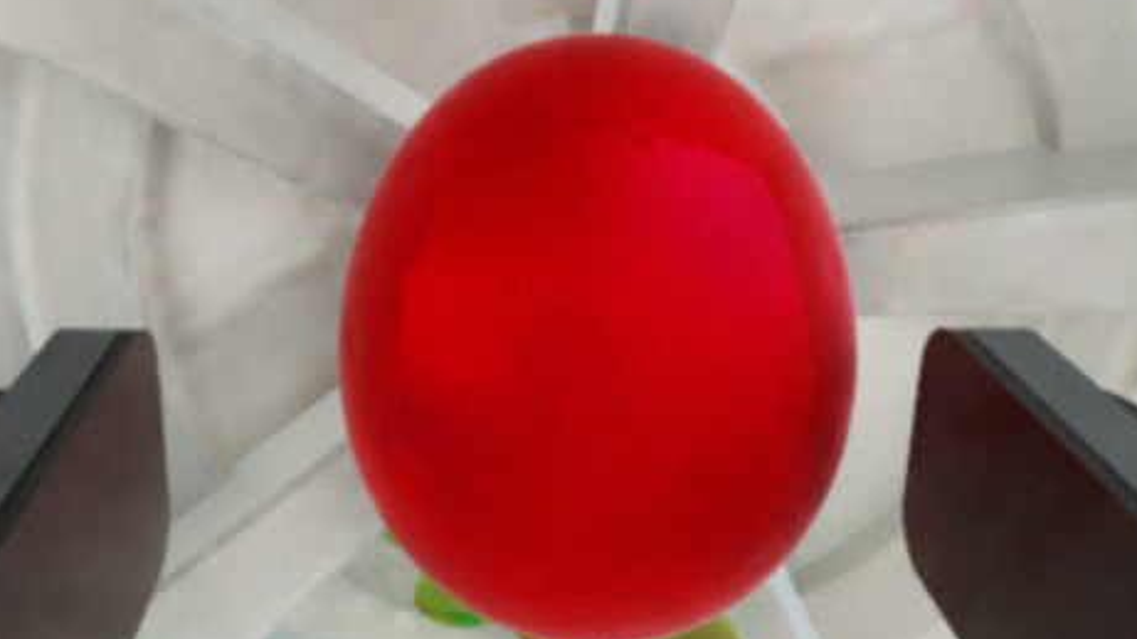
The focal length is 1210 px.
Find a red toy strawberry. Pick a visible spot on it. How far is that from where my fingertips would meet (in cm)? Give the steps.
Where the fingertips would meet: pixel (538, 439), depth ≈ 10.1 cm
Red toy strawberry: pixel (538, 346), depth ≈ 9.1 cm
Forward = object depth − fingertip depth = 9.1 − 10.1 = -1.0 cm
Right of the fingertips ≈ -0.1 cm
Down from the fingertips ≈ -0.9 cm
Total distance = √(forward² + right² + down²) = √((-1.0)² + (-0.1)² + (-0.9)²) = 1.3 cm
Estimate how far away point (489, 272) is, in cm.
9.2
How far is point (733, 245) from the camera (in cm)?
9.2
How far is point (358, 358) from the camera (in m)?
0.103
